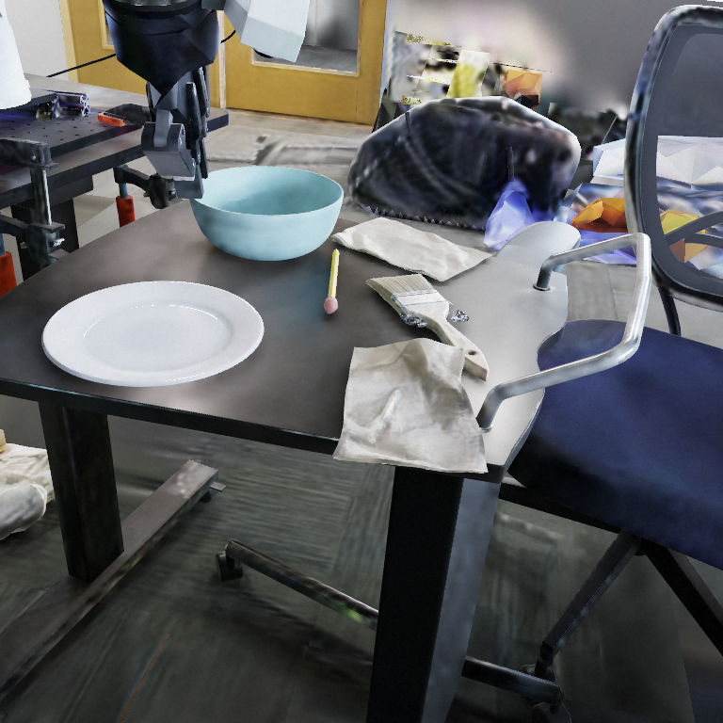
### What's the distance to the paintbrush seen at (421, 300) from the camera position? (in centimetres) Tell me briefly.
The z-distance from the camera to the paintbrush seen at (421, 300) is 77.0 cm.

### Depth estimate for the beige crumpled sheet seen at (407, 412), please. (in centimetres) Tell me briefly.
In camera coordinates, the beige crumpled sheet seen at (407, 412) has a depth of 61.4 cm.

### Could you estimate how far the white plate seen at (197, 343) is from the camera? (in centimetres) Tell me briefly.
The camera is separated from the white plate seen at (197, 343) by 69.2 cm.

